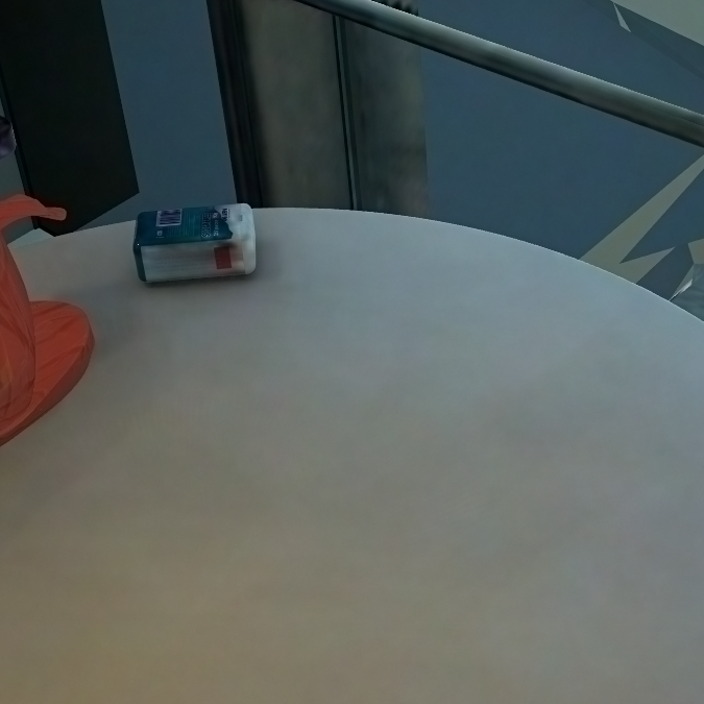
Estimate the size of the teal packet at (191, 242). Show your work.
Actual size ≈ 9.7 cm
Edge pixels: (132, 248), (255, 237)
Size in pixels = √((255 - 132)² + (248 - 237)²) = 123 px
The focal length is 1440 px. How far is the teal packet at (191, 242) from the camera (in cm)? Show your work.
Depth = focal length · actual size / size in pixels = 1440 · 9.7 / 123 = 113.6 cm
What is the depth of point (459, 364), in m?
1.058
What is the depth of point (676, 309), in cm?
109.2
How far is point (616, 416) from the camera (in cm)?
100.2
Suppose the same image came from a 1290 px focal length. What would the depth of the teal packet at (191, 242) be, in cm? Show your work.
Depth = focal length · actual size / size in pixels = 1290 · 9.7 / 123 = 101.7 cm
